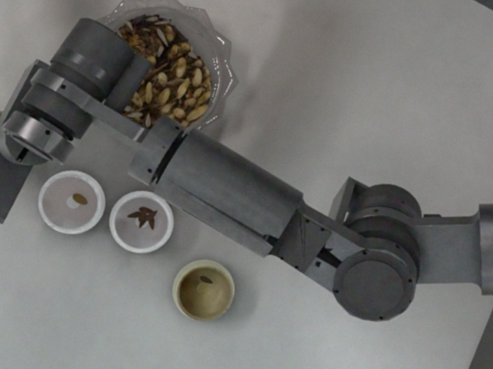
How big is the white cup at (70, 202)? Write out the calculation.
Real size ≈ 7.6 cm
Edges: (38, 202), (105, 202)
Size in pixels = 105 - 38 = 67 px
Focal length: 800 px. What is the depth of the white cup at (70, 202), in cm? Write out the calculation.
Distance = focal length * real size / size in pixels = 800 * 7.6 / 67 = 90.7 cm
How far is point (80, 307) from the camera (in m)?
1.002
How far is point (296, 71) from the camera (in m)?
1.063
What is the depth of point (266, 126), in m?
1.054
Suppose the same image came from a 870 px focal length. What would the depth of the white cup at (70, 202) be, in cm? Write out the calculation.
Distance = focal length * real size / size in pixels = 870 * 7.6 / 67 = 98.7 cm
